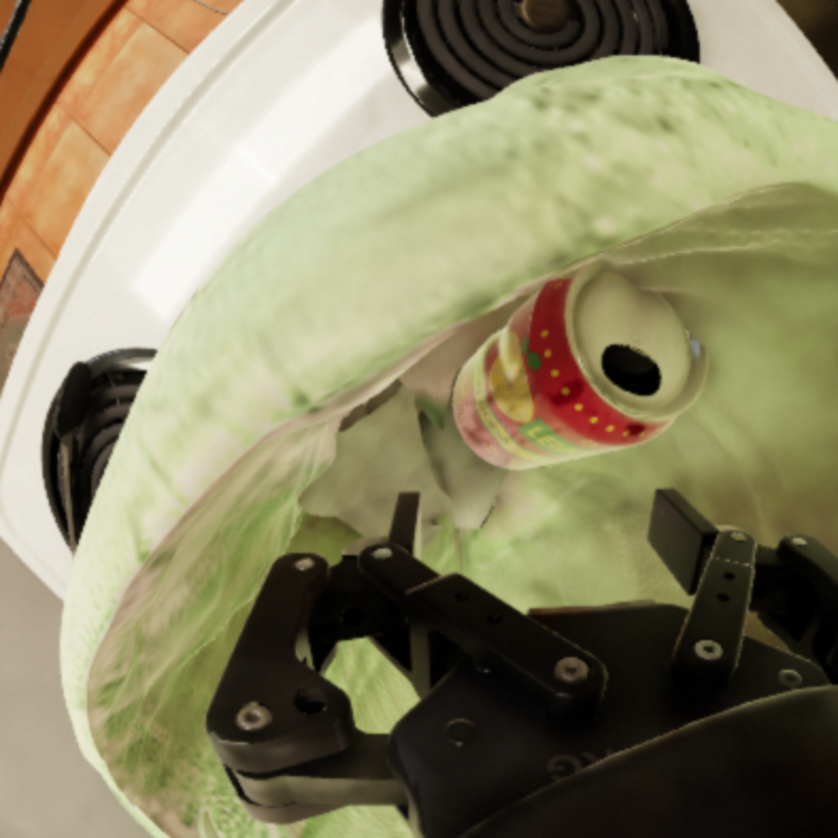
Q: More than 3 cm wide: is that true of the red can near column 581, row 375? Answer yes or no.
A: yes
